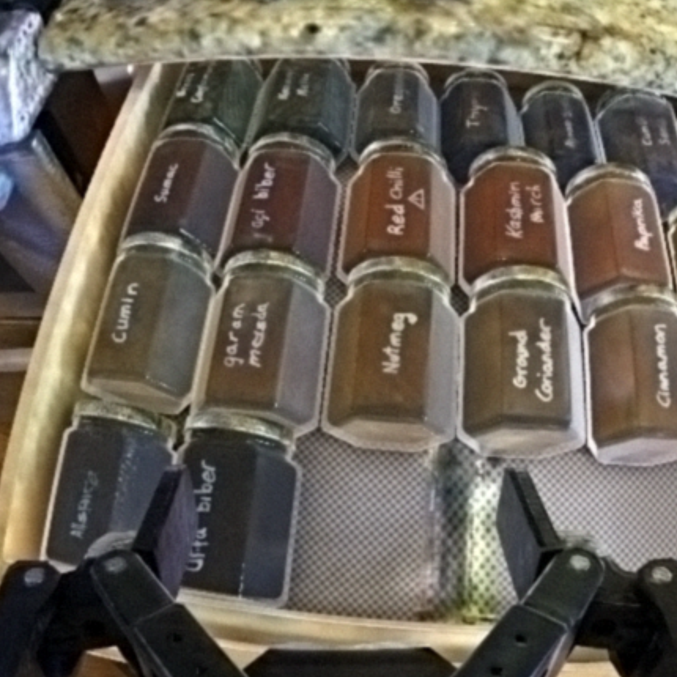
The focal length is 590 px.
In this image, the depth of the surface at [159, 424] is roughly 330mm.
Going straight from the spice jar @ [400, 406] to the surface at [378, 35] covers 225mm.
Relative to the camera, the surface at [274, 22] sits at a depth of 337mm.
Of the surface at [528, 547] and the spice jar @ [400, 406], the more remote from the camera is the spice jar @ [400, 406].
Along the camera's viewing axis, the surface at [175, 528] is 141mm out.
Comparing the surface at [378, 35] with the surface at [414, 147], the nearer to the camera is the surface at [378, 35].
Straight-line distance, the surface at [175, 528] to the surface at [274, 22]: 314mm.
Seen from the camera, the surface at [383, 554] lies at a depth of 341mm.
